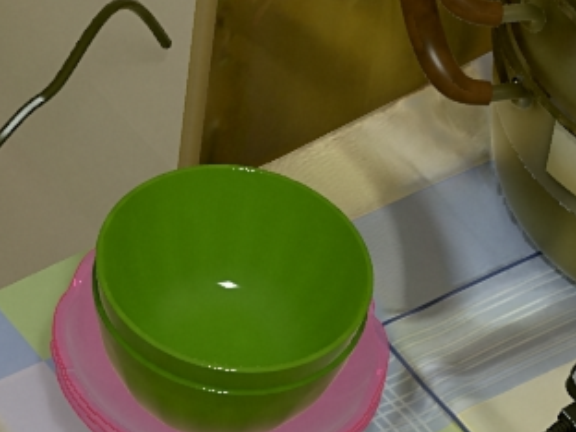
How far from the camera would you say the green bowl at (x=174, y=394) is? [meters] Roughly is fine.
Approx. 2.3 meters.
Please tell me the depth of pixel (x=331, y=312) as seen from the camera. [meters] Roughly is fine.
Approx. 2.3 meters.
How much distance separates the camera from pixel (x=333, y=360)? [meters] Roughly is fine.
Approx. 2.3 meters.
Tell me the distance from the camera to pixel (x=250, y=252). [meters] Roughly is fine.
Approx. 2.4 meters.
